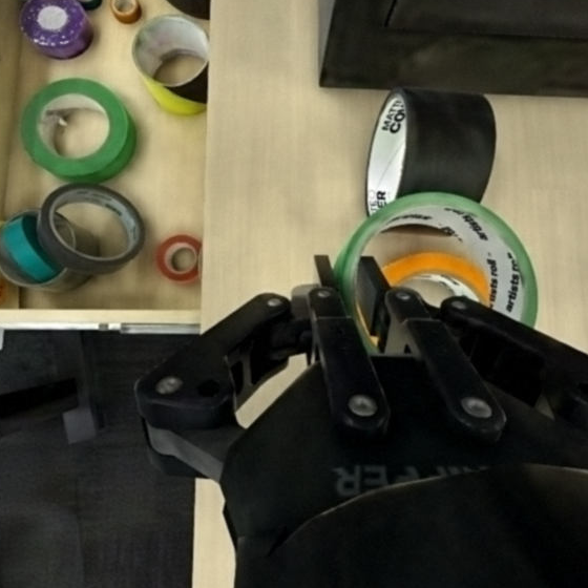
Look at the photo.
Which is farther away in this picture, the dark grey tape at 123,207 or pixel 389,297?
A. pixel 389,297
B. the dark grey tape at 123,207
B.
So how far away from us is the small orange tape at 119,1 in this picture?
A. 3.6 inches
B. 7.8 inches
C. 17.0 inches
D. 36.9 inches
C.
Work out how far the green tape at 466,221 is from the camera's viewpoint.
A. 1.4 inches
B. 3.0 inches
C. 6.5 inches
C.
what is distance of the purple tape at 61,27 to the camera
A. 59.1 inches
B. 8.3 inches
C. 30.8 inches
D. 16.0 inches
D.
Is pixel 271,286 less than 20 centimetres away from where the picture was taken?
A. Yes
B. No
B.
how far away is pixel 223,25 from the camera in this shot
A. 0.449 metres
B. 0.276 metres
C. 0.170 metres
B.
